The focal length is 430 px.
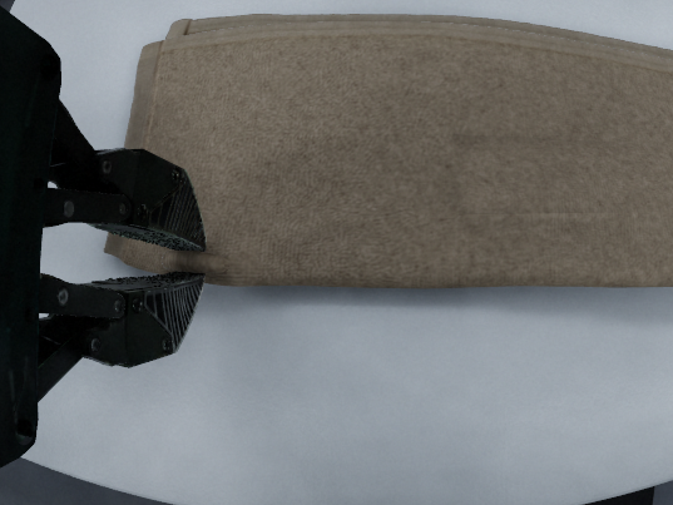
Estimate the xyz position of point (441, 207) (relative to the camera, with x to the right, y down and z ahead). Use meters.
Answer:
(0.051, -0.022, 0.203)

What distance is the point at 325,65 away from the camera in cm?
22.8

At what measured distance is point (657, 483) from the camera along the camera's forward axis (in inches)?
6.86

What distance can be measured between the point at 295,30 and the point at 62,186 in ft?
0.615

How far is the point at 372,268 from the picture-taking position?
0.202 metres

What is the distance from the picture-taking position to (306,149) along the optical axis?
0.218 metres

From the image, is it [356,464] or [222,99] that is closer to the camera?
[356,464]

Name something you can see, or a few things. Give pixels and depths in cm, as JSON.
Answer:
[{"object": "long brown towel", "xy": [318, 145], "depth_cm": 21.8}]

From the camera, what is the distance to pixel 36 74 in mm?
61

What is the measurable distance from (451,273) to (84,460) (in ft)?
0.792

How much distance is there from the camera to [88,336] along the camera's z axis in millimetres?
103

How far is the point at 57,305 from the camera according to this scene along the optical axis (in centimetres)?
9.0

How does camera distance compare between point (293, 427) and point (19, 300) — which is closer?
point (19, 300)

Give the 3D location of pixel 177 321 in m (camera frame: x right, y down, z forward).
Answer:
(-0.062, 0.027, 0.157)

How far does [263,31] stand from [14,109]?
0.211m

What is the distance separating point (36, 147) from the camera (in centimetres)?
6.5

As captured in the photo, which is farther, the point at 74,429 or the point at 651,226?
the point at 74,429

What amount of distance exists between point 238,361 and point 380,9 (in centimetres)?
22.4
